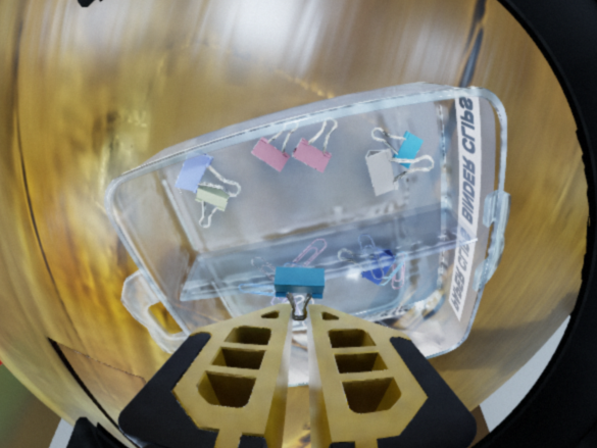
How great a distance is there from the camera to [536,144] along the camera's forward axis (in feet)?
0.39

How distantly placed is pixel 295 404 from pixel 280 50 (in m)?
0.31

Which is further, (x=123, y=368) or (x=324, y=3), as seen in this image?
(x=123, y=368)

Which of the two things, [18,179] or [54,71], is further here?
[18,179]

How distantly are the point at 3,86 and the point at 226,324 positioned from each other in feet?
0.68

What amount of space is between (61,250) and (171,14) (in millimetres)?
176

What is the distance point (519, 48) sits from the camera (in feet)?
0.30

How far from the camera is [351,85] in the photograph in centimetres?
10.7

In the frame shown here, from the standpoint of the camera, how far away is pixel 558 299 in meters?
0.20

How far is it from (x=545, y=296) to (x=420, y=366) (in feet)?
0.87

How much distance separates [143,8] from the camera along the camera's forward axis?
83mm

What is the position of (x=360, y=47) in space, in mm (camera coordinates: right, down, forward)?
(27, -75, 99)

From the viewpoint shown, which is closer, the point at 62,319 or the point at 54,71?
the point at 54,71

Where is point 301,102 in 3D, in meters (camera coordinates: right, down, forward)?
(0.002, -0.052, 0.111)

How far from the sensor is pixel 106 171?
123 millimetres

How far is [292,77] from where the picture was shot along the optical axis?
0.10 m

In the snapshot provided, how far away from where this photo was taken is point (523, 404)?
0.9 cm
